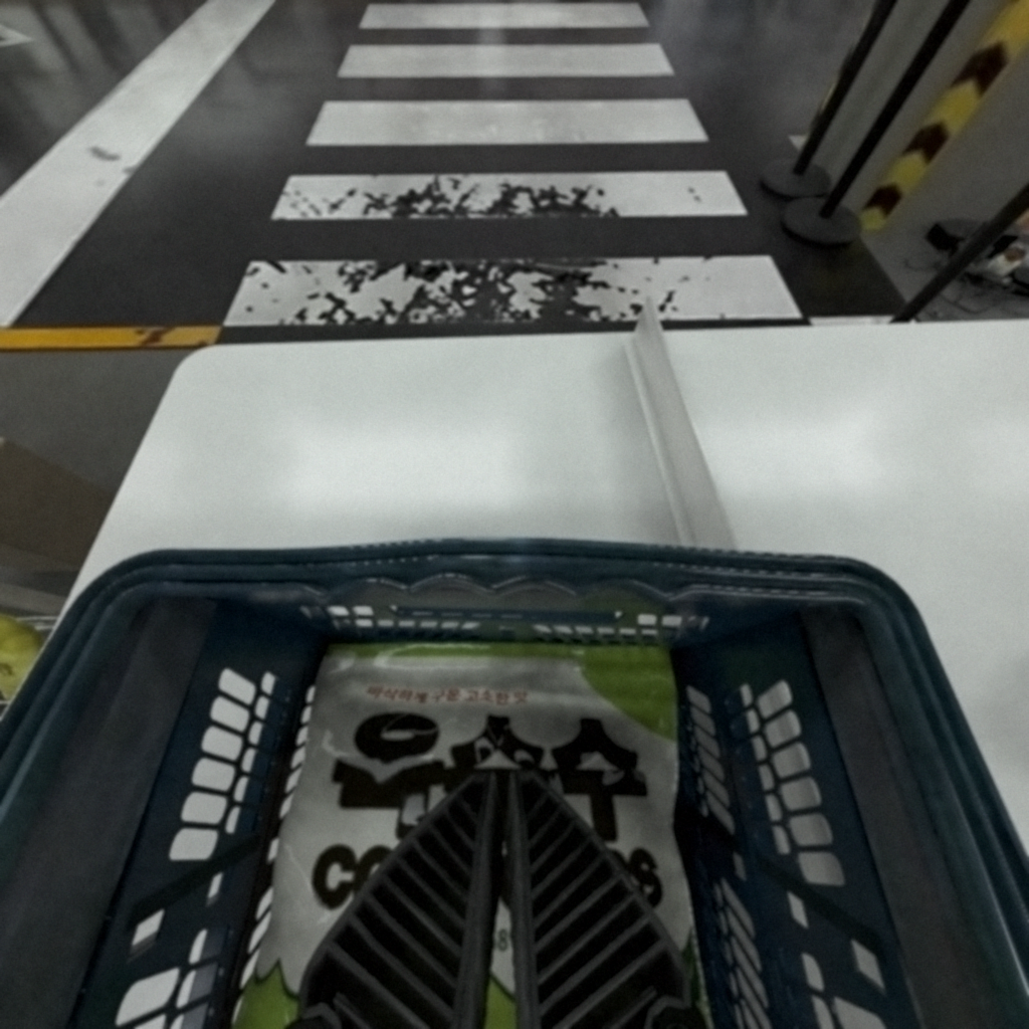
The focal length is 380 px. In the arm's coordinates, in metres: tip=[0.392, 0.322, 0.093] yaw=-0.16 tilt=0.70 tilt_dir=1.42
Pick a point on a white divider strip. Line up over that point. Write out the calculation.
White divider strip: at (695, 474)
Where the gripper would land: (507, 786)
Error right in the image: about 0.127 m
Error up in the image: about 0.166 m
Image right, in the arm's axes = (cos(yaw), sin(yaw)) = (cos(-0.16), sin(-0.16)) = (0.987, -0.159)
Image up, in the arm's axes = (-sin(yaw), cos(yaw)) = (0.159, 0.987)
Move = error right * image right + error up * image up = 0.127 * (0.987, -0.159) + 0.166 * (0.159, 0.987) = (0.152, 0.144) m
Target = tip + move = (0.392, 0.322) + (0.152, 0.144) = (0.544, 0.466) m
Distance to move = sqrt(0.152^2 + 0.144^2) = 0.209 m
Lined up to begin with (within 0.02 m)? 0.209 >= 0.02, so no
